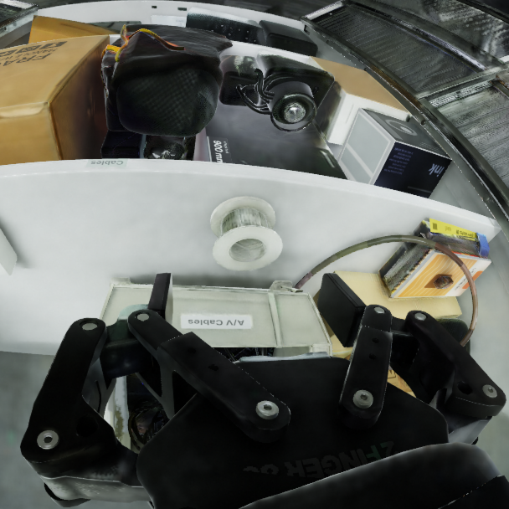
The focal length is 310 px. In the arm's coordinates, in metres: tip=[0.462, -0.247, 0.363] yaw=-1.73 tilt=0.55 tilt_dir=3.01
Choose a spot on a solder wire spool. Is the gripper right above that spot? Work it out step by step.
Solder wire spool: at (236, 239)
Where the gripper would land: (209, 71)
Gap right in the picture ≈ 0.006 m
Gap up in the picture ≈ -0.031 m
Picture right, in the arm's axes = (cos(yaw), sin(yaw)) = (cos(-1.73), sin(-1.73)) = (-0.159, -0.987)
Picture up, in the arm's axes = (-sin(yaw), cos(yaw)) = (0.987, -0.159)
Move = gap right × picture right + gap up × picture up = 0.006 × (-0.159, -0.987) + (-0.031) × (0.987, -0.159) = (-0.032, -0.001) m
Goal = tip + move = (0.462, -0.247) + (-0.032, -0.001) = (0.430, -0.248) m
Length of the move = √((-0.032)² + (-0.001)²) = 0.032 m
Lined up (within 0.02 m)? 0.032 ≥ 0.02, so no
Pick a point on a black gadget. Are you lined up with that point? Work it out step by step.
Black gadget: at (279, 97)
Where the gripper would land: (209, 71)
Gap right in the picture ≈ 0.104 m
Gap up in the picture ≈ -0.040 m
Picture right, in the arm's axes = (cos(yaw), sin(yaw)) = (cos(-1.73), sin(-1.73)) = (-0.159, -0.987)
Picture up, in the arm's axes = (-sin(yaw), cos(yaw)) = (0.987, -0.159)
Move = gap right × picture right + gap up × picture up = 0.104 × (-0.159, -0.987) + (-0.040) × (0.987, -0.159) = (-0.056, -0.096) m
Goal = tip + move = (0.462, -0.247) + (-0.056, -0.096) = (0.406, -0.343) m
Length of the move = √((-0.056)² + (-0.096)²) = 0.111 m
Lined up (within 0.02 m)? 0.111 ≥ 0.02, so no
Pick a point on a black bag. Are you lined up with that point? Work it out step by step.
Black bag: at (152, 88)
Where the gripper would land: (209, 71)
Gap right in the picture ≈ -0.069 m
Gap up in the picture ≈ -0.006 m
Picture right, in the arm's axes = (cos(yaw), sin(yaw)) = (cos(-1.73), sin(-1.73)) = (-0.159, -0.987)
Picture up, in the arm's axes = (-sin(yaw), cos(yaw)) = (0.987, -0.159)
Move = gap right × picture right + gap up × picture up = -0.069 × (-0.159, -0.987) + (-0.006) × (0.987, -0.159) = (0.005, 0.069) m
Goal = tip + move = (0.462, -0.247) + (0.005, 0.069) = (0.467, -0.178) m
Length of the move = √(0.005² + 0.069²) = 0.069 m
Lined up (within 0.02 m)? 0.069 ≥ 0.02, so no
